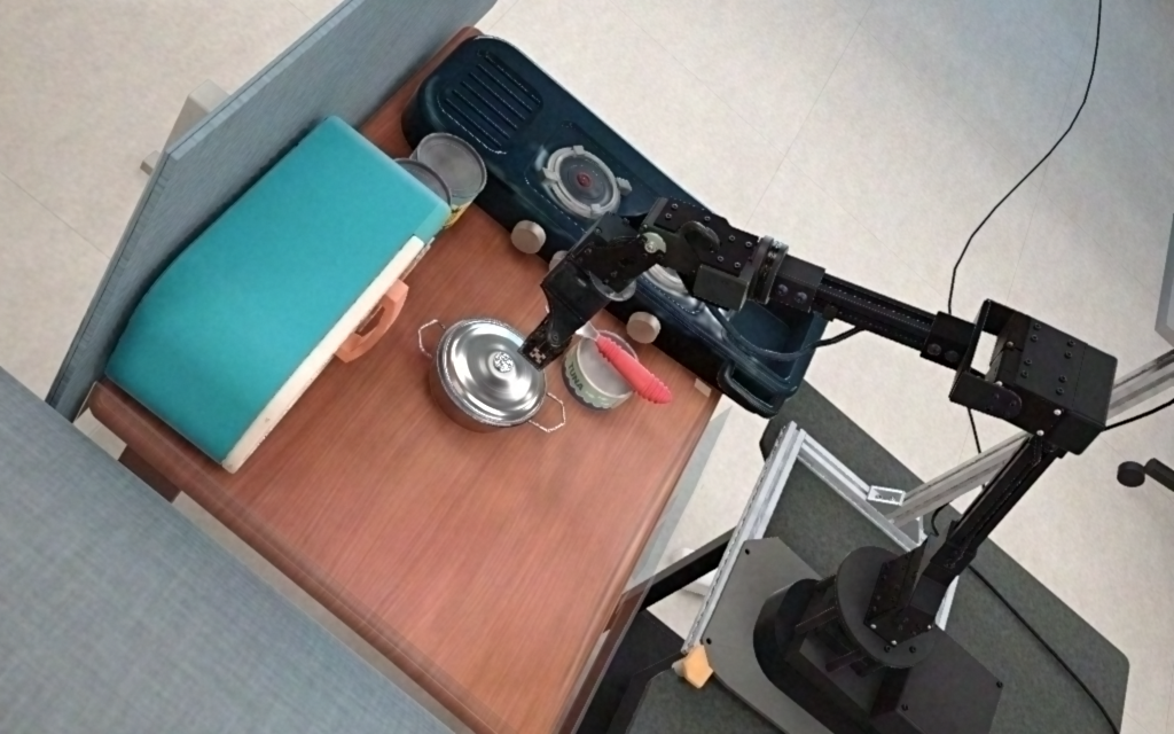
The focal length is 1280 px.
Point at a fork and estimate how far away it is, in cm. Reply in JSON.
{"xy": [659, 393], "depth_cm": 109.8}
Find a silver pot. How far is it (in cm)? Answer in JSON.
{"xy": [437, 374], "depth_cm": 101.3}
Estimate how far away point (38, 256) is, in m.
1.649
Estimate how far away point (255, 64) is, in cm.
198.6
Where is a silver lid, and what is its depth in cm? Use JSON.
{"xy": [497, 377], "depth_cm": 101.1}
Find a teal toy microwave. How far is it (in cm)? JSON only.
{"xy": [194, 364], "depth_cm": 80.1}
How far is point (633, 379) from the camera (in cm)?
109.1
